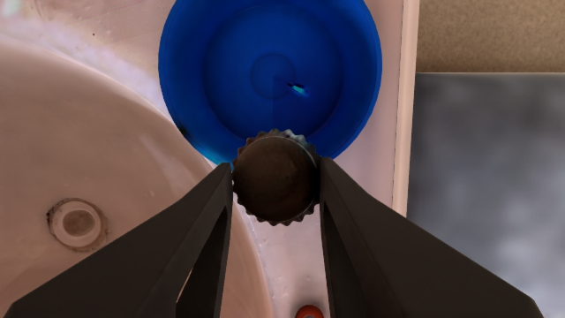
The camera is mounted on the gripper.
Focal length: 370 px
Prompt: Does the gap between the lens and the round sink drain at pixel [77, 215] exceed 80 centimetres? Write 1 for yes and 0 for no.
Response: 0

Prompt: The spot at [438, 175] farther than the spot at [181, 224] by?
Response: 17.1 centimetres

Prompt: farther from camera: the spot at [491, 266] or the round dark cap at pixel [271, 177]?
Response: the spot at [491, 266]

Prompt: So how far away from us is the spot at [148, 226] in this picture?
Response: 7.6 centimetres

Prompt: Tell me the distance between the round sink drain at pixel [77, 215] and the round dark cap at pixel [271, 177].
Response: 46.9 centimetres

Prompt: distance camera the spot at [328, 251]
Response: 10.6 centimetres

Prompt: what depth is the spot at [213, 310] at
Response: 10.1 centimetres

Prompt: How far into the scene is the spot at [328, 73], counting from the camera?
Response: 21.5 centimetres

